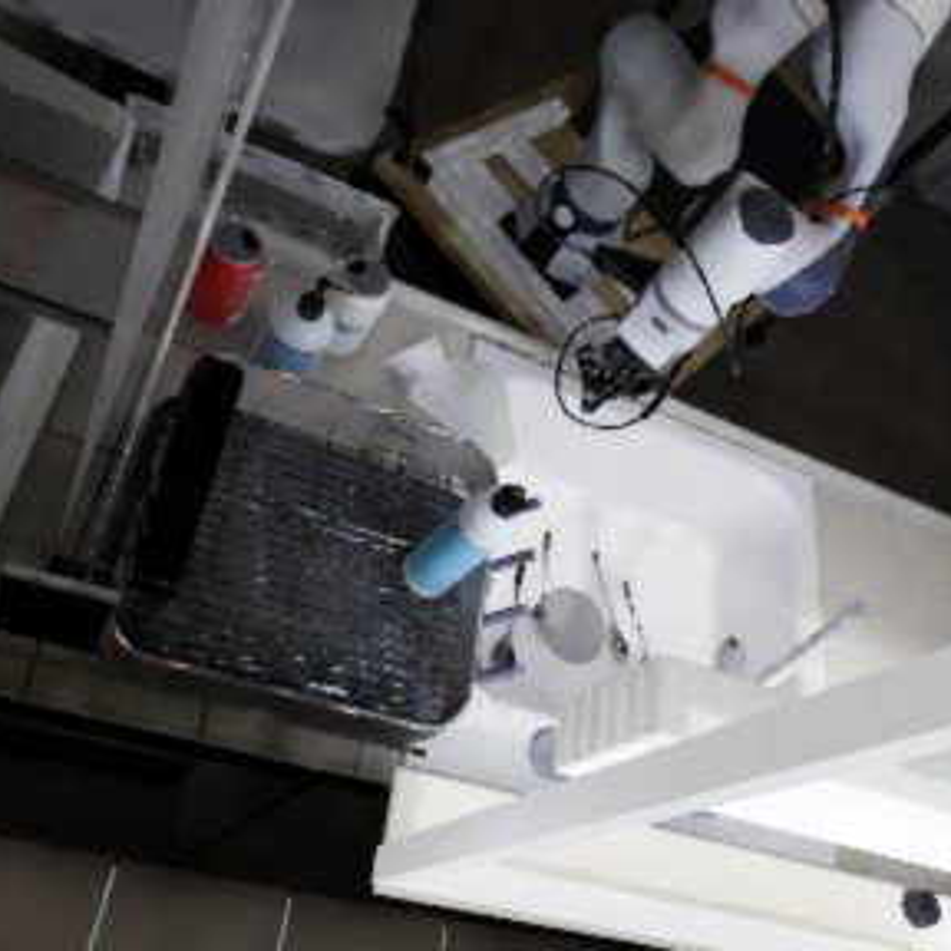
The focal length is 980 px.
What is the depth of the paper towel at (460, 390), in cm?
121.8
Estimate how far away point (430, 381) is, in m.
1.188
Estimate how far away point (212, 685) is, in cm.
82.0
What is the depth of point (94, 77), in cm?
228.7
